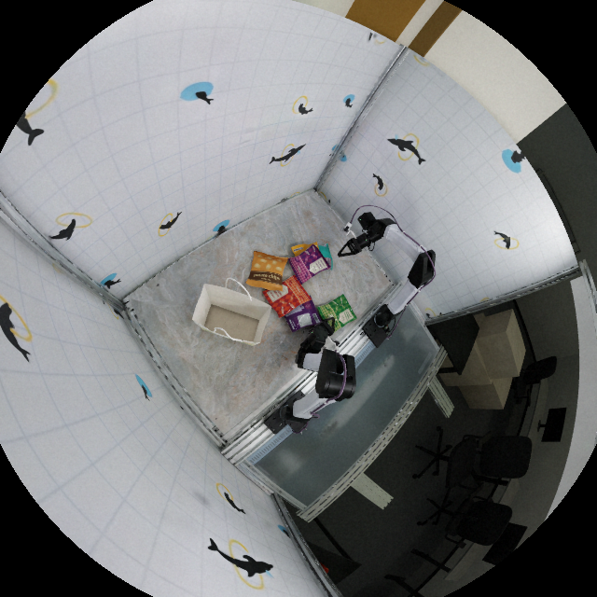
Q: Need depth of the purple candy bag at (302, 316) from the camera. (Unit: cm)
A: Roughly 94.1 cm.
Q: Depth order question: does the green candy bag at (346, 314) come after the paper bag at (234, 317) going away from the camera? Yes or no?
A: Yes.
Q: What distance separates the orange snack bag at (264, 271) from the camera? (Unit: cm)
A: Roughly 94.5 cm.
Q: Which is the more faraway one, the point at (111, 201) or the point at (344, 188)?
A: The point at (344, 188).
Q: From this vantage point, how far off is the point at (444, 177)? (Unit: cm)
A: Roughly 70.2 cm.
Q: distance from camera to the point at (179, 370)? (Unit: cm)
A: Roughly 76.1 cm.
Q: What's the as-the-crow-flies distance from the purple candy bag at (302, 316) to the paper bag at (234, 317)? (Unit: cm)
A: Roughly 27.7 cm.
